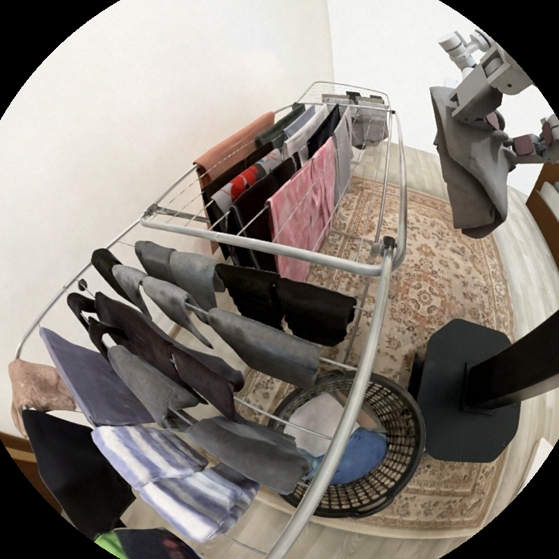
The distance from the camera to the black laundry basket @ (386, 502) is 0.321m.
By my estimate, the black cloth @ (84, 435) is 0.170m from the camera.
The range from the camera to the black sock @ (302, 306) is 0.232m.
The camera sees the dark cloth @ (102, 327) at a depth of 0.208m.
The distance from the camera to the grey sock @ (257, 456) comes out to 0.117m.
